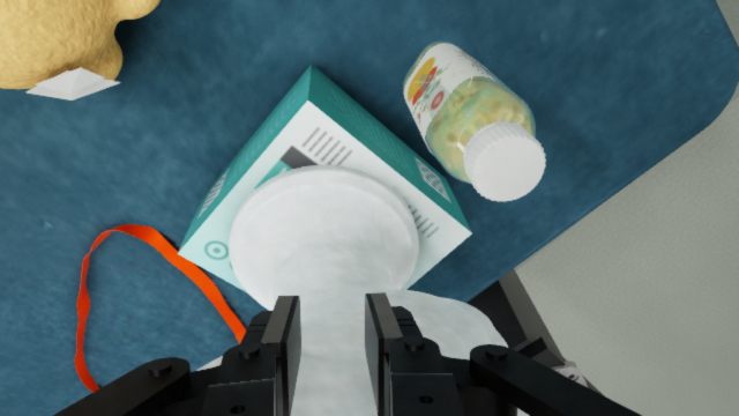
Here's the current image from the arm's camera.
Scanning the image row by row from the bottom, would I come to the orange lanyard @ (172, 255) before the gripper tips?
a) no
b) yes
a
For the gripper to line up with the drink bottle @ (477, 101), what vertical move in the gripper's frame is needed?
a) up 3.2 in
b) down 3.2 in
a
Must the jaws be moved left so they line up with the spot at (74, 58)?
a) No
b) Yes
b
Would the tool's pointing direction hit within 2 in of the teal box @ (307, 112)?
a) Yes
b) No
b
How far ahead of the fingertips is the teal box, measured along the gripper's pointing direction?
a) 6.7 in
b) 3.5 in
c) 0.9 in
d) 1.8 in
a
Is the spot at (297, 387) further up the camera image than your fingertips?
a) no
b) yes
a
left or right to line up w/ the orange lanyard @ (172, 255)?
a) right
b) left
b
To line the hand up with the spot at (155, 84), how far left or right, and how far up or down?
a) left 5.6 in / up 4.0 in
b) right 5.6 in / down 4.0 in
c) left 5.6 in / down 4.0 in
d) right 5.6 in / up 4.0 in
a
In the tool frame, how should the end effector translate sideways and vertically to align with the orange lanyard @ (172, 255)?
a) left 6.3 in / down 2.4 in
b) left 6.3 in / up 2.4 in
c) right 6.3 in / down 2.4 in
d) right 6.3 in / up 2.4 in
a
